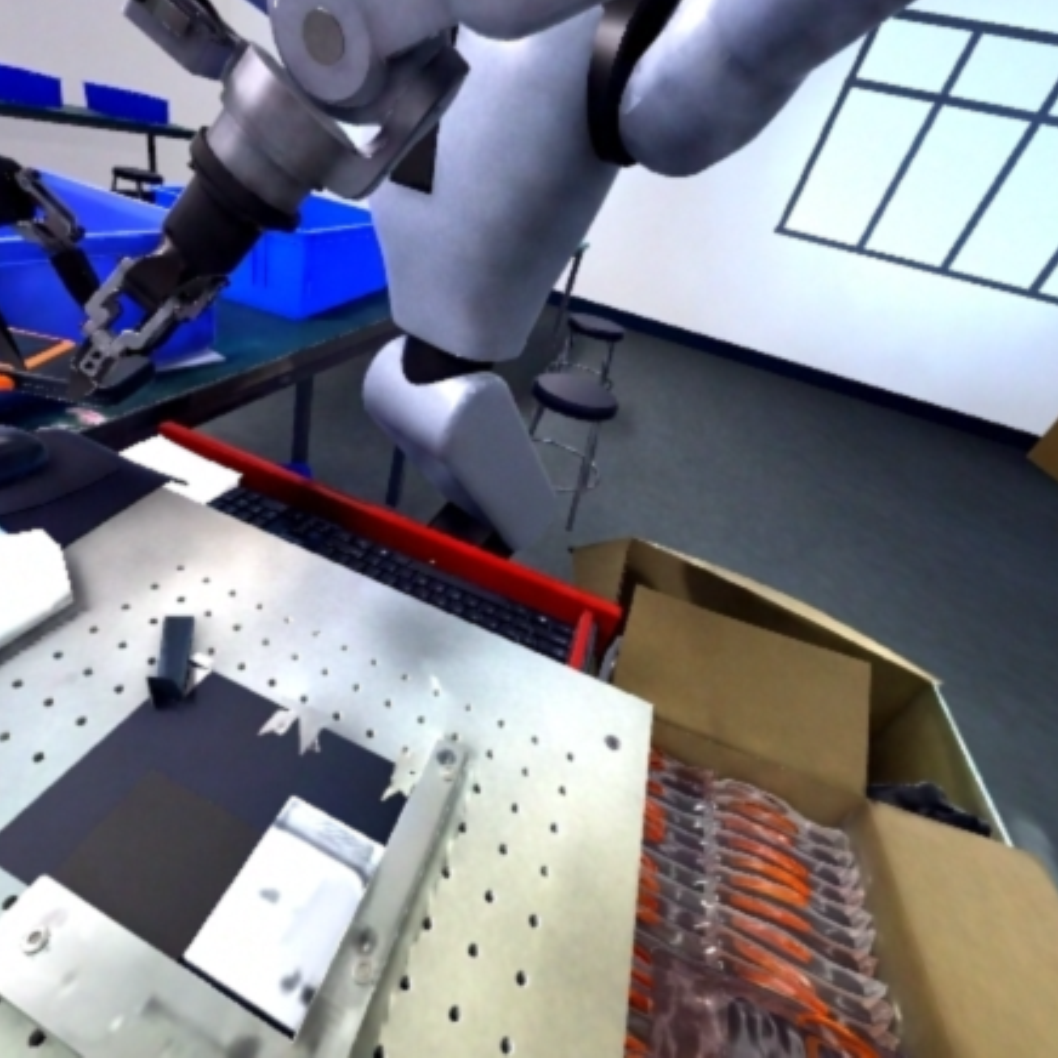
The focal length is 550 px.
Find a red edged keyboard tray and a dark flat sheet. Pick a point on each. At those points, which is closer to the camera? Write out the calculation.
Red edged keyboard tray: pixel (593, 622), depth ≈ 57.4 cm
Dark flat sheet: pixel (209, 886), depth ≈ 26.2 cm
Compare the depths: 26.2 < 57.4
Closer to the camera: dark flat sheet
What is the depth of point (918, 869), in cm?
55.6
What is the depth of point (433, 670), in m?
0.402
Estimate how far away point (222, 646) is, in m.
0.381
